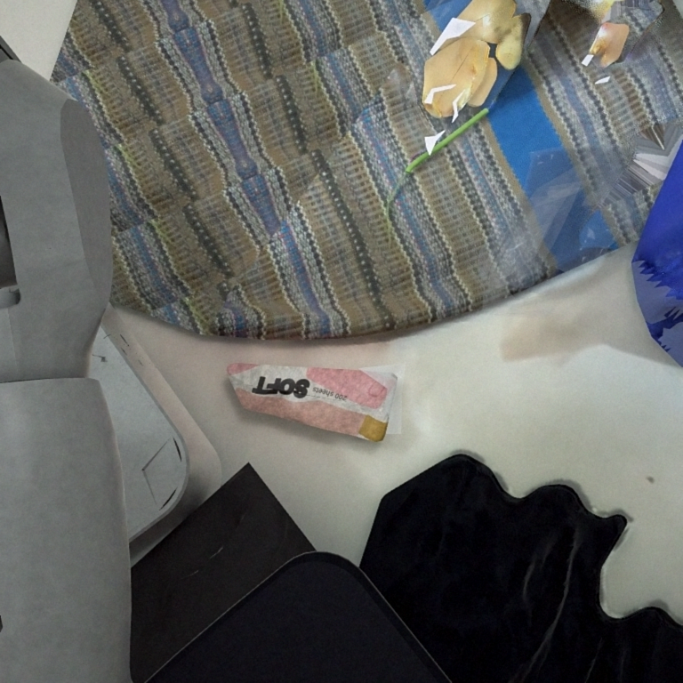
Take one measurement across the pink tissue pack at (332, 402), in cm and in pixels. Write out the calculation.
Physical size ≈ 16.9 cm
Edge pixels: (240, 402), (401, 402)
Apparent size = 401 − 240 = 161 px
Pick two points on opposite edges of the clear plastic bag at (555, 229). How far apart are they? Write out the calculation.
Physical size ≈ 12.0 cm
Edge pixels: (507, 206), (606, 254)
Apparent size = √((606 − 507)² + (254 − 206)²) = 110 px
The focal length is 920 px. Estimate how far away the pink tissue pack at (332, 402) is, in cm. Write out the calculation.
Distance from the camera = focal length × physical size / apparent size = 920 × 16.9 / 161 = 96.6 cm
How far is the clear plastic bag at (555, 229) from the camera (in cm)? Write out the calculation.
Distance from the camera = focal length × physical size / apparent size = 920 × 12.0 / 110 = 100.4 cm
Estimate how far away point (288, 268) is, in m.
1.03
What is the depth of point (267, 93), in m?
1.06
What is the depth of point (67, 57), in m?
1.07
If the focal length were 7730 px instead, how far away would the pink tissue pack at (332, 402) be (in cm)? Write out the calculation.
Distance from the camera = focal length × physical size / apparent size = 7730 × 16.9 / 161 = 811.4 cm
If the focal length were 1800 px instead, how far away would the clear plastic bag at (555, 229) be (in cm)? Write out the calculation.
Distance from the camera = focal length × physical size / apparent size = 1800 × 12.0 / 110 = 196.4 cm
